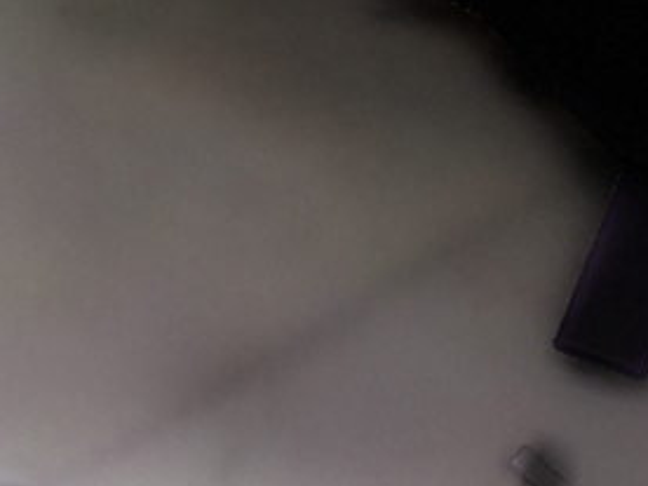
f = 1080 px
Query: Point (644,10) — depth?
Result: I'd estimate 7.0 inches.
Query: Point (487,238) — depth?
Result: I'd estimate 6.6 inches.
Query: Point (163,19) — depth?
Result: I'd estimate 7.4 inches.
Query: Point (496,409) — depth?
Result: I'd estimate 6.1 inches.
Query: Point (569,343) — depth?
Result: I'd estimate 6.1 inches.
Query: Point (76,250) — depth?
Result: I'd estimate 6.6 inches.
Query: How far from the camera would you say point (118,299) is?
Result: That's 6.4 inches.
